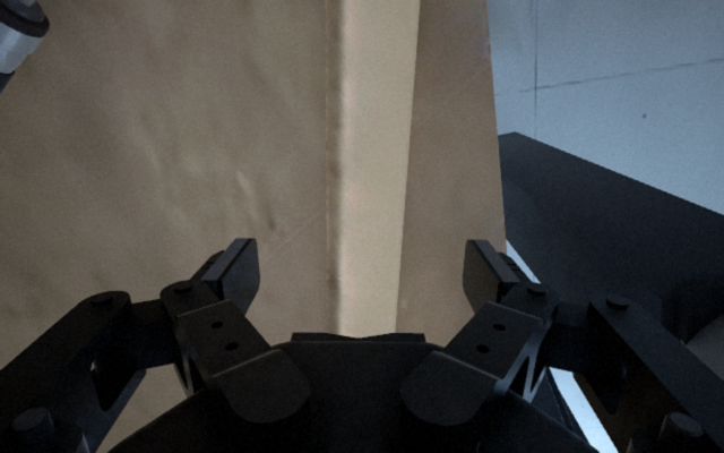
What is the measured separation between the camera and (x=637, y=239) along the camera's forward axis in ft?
1.31

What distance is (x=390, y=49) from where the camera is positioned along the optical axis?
9.35 inches

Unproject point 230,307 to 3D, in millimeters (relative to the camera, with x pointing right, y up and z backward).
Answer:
(-30, -19, -88)

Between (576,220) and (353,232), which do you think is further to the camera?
(576,220)

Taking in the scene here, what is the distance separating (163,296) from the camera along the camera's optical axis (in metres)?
0.10

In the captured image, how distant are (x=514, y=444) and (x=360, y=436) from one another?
25 millimetres

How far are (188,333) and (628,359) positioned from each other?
0.09 meters

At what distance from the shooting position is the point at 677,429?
6.4 cm

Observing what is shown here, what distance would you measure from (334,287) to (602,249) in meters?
0.29

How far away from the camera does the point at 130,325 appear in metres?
0.10

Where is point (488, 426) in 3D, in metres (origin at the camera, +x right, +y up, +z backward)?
(0.021, -0.034, -0.065)

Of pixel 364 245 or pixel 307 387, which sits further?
pixel 364 245

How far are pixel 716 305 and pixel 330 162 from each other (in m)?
0.31

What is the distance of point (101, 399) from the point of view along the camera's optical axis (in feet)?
0.31

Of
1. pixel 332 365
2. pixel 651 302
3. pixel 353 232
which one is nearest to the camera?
pixel 332 365

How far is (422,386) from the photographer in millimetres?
62

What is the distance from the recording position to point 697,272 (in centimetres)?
32.9
